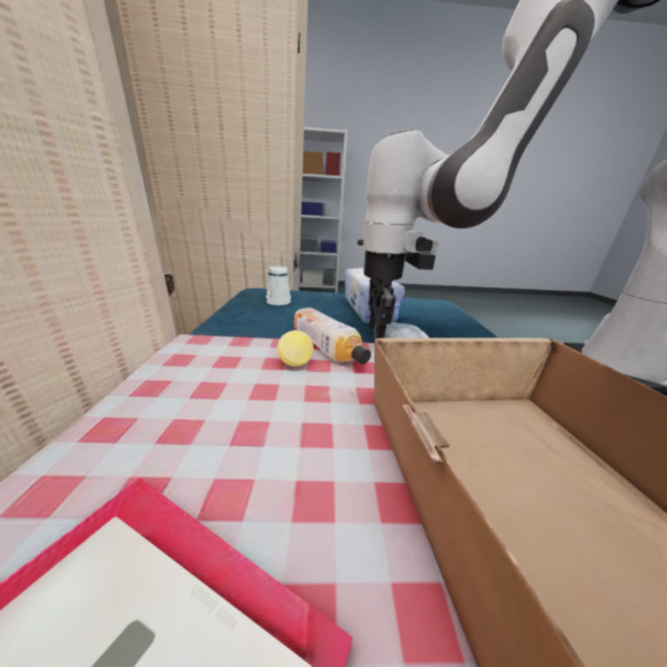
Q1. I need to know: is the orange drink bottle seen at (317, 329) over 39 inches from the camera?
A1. No

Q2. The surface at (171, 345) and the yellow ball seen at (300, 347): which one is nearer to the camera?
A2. The yellow ball seen at (300, 347)

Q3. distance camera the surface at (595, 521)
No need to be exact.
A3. 10 inches

